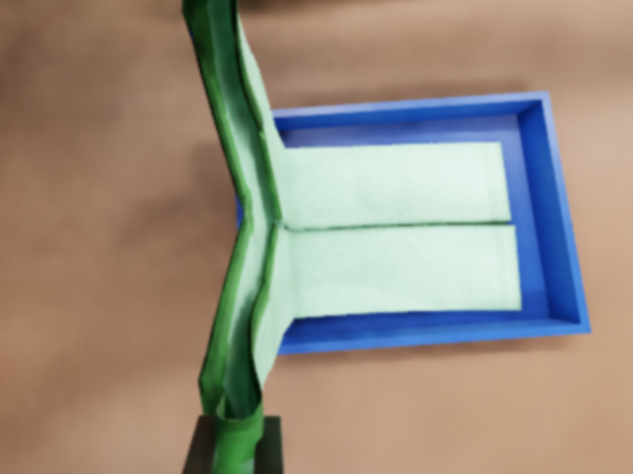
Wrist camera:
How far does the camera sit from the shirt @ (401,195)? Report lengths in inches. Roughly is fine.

Approx. 15 inches.

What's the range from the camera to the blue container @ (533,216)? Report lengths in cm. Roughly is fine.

Approx. 40 centimetres.

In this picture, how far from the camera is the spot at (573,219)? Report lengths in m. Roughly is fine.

Approx. 0.41 metres.

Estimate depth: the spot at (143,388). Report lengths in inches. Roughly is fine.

Approx. 13 inches.

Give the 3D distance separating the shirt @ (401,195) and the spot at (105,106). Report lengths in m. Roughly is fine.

Approx. 0.32 metres.

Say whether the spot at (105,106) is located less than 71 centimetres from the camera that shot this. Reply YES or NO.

YES.

